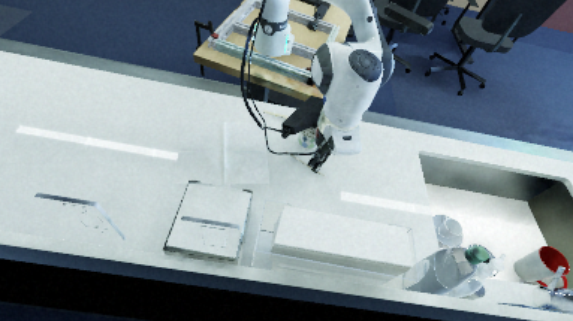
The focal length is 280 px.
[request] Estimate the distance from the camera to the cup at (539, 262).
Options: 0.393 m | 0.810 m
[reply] 0.810 m
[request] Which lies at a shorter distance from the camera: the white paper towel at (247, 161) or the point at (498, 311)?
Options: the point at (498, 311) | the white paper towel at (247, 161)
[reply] the point at (498, 311)
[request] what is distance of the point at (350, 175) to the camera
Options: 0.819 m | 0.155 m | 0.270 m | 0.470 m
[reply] 0.819 m
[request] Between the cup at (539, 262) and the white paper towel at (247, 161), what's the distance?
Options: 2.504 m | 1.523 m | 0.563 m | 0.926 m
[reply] 0.926 m
